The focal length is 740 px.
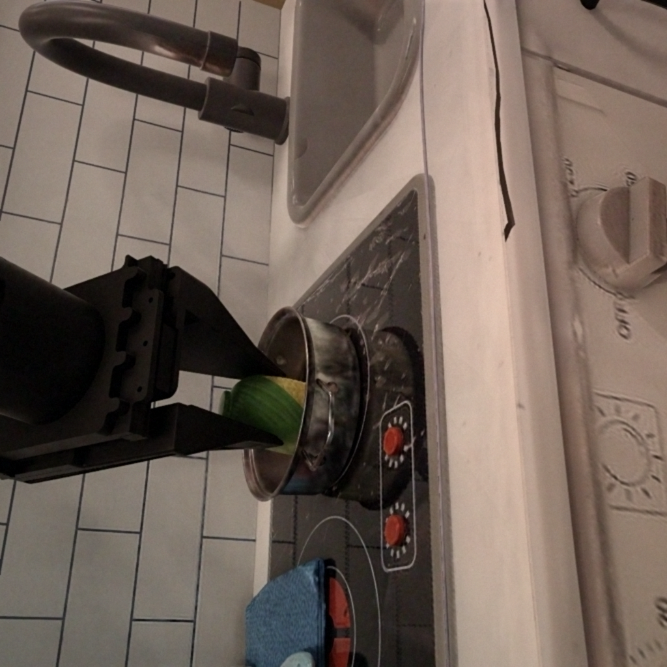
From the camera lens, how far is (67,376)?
293mm

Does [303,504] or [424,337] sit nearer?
[424,337]

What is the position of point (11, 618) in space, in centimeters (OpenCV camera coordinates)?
(-17.7, 15.7, 40.9)

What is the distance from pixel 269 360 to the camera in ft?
1.221

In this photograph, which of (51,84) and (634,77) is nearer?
(634,77)

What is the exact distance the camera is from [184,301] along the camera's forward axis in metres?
0.324

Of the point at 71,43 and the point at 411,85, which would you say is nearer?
the point at 411,85

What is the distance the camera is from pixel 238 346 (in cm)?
35.2

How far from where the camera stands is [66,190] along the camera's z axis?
51.0 centimetres

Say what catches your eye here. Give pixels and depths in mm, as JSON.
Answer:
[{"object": "silver pot", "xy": [333, 382], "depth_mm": 344}, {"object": "oven knob", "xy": [622, 215], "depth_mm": 298}]

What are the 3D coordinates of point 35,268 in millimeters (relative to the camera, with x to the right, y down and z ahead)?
(-194, -43, 483)

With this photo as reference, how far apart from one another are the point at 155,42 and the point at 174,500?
0.273 meters

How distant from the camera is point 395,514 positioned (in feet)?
1.005

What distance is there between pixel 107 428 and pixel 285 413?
96 mm

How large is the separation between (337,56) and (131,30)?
206mm

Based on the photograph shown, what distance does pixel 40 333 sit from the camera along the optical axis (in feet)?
0.923

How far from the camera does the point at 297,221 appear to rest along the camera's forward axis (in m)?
0.490

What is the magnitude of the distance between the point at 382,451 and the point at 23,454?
154 millimetres
